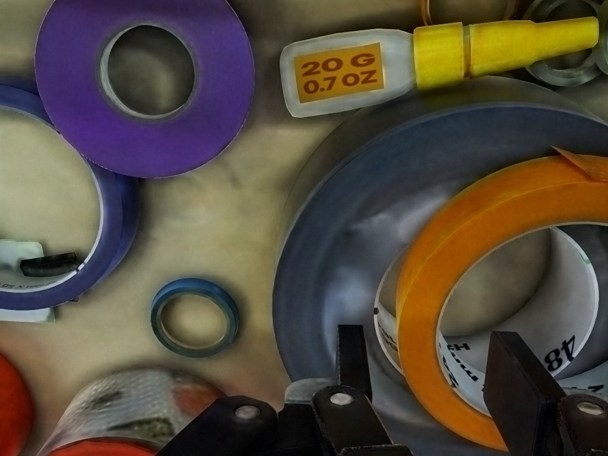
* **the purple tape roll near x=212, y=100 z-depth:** 21.2 centimeters.
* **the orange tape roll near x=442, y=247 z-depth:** 18.3 centimeters.
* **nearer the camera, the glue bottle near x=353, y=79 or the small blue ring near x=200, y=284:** The glue bottle.
